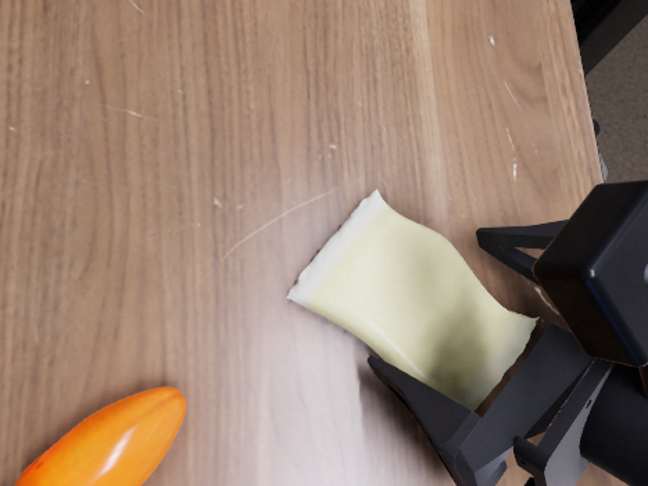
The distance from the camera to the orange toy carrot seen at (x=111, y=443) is 24.0 centimetres.
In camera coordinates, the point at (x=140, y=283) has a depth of 29.7 centimetres.
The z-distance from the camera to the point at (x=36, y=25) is 33.1 centimetres.
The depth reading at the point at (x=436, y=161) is 34.3 centimetres.
